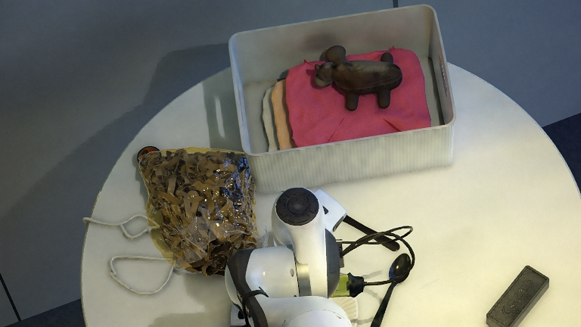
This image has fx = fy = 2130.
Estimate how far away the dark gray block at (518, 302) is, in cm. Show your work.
Real size ≈ 5.5 cm
Edges: (505, 291), (529, 311)
Apparent size = √((529 − 505)² + (311 − 291)²) = 31 px
Distance = focal length × real size ÷ apparent size = 2130 × 5.5 ÷ 31 = 377.9 cm
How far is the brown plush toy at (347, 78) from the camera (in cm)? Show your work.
Real size ≈ 15.0 cm
Edges: (316, 74), (398, 85)
Apparent size = √((398 − 316)² + (85 − 74)²) = 83 px
Distance = focal length × real size ÷ apparent size = 2130 × 15.0 ÷ 83 = 384.9 cm
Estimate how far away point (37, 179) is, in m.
4.54
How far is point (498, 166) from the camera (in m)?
3.87
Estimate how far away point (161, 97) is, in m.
4.45
